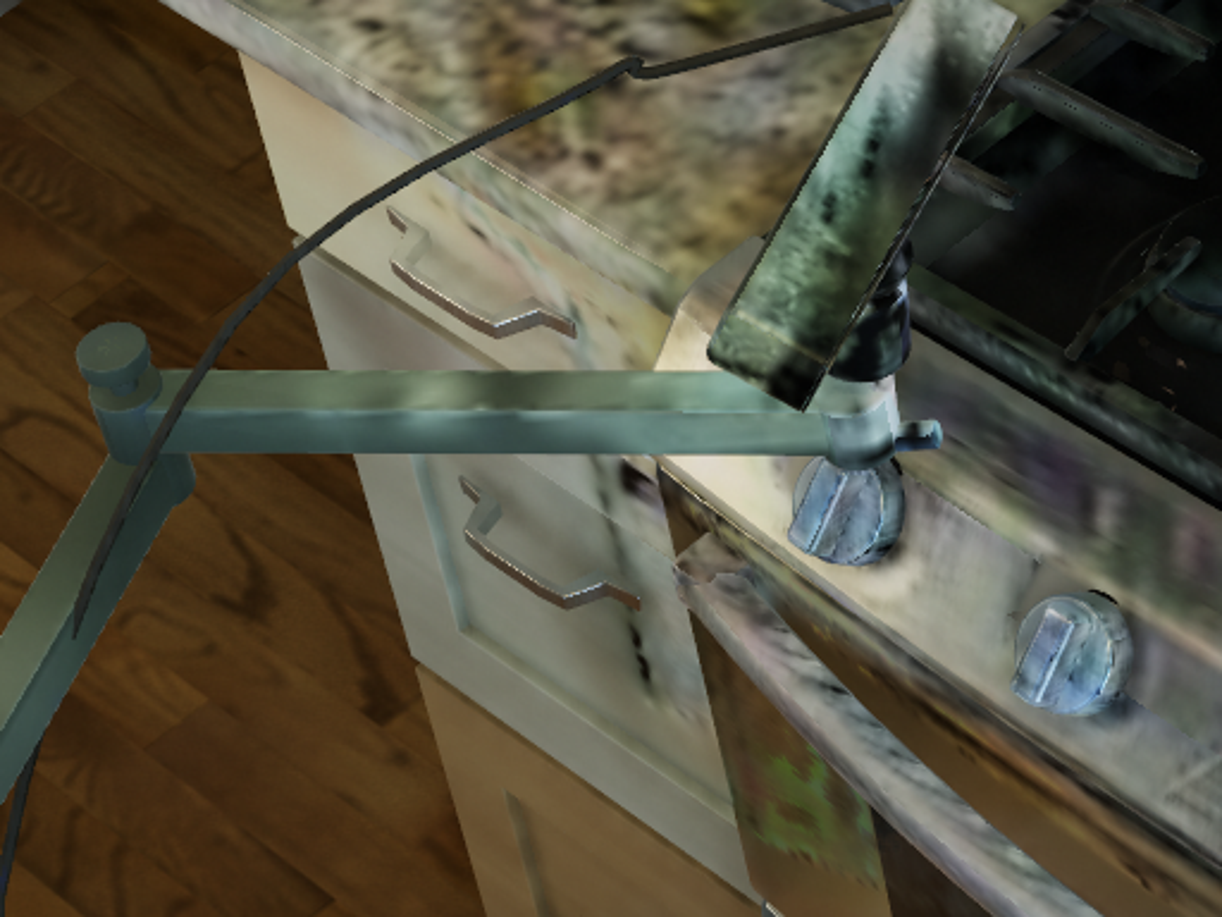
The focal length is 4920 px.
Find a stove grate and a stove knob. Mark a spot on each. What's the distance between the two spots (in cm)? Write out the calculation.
Stove grate: at (1027, 357), depth ≈ 196.1 cm
Stove knob: at (1096, 653), depth ≈ 186.0 cm
Gap across the image ≈ 11.5 cm
Depth gap = 196.1 − 186.0 = 10.1 cm
Total distance = √(gap across the image² + depth gap²) = √(11.5² + 10.1²) = 15.3 cm
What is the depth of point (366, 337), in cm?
239.7
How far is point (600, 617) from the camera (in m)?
2.399
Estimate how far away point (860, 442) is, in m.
1.582
